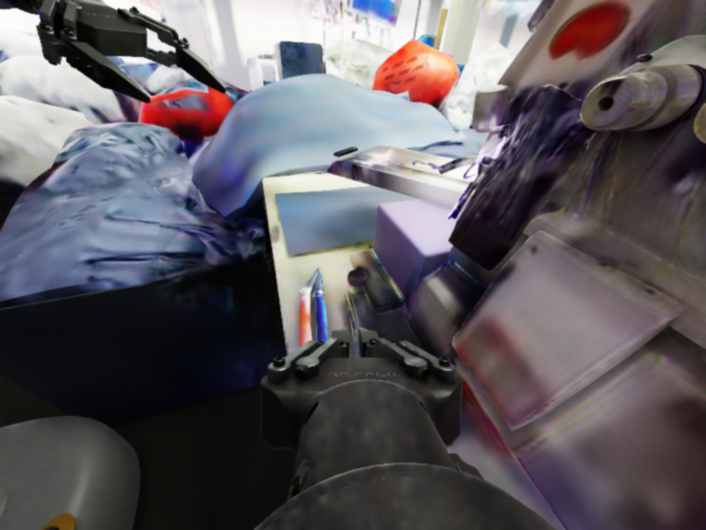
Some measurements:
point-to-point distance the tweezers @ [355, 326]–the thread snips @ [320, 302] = 1.9 inches
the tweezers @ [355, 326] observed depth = 9.2 inches
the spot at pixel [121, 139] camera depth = 34.8 inches
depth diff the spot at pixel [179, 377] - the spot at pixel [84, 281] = 10.1 inches
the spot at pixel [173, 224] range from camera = 27.0 inches
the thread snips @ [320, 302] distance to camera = 10.1 inches
